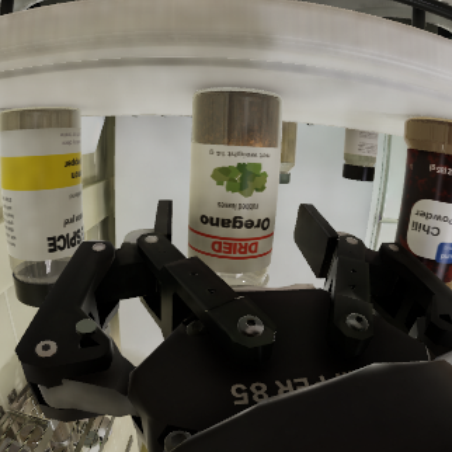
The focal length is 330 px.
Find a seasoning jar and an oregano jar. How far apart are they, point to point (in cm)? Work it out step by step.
Seasoning jar: at (25, 155), depth: about 20.8 cm
Oregano jar: at (225, 114), depth: about 12.9 cm
Gap across the image: about 12.5 cm
Depth gap = 20.8 - 12.9 = 7.9 cm
Straight-line distance = sqrt(gap across the image^2 + depth gap^2) = sqrt(12.5^2 + 7.9^2) = 14.8 cm
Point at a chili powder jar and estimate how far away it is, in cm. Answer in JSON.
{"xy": [430, 240], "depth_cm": 13.4}
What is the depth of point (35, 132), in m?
0.206
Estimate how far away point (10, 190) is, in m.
0.217
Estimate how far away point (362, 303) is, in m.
0.078
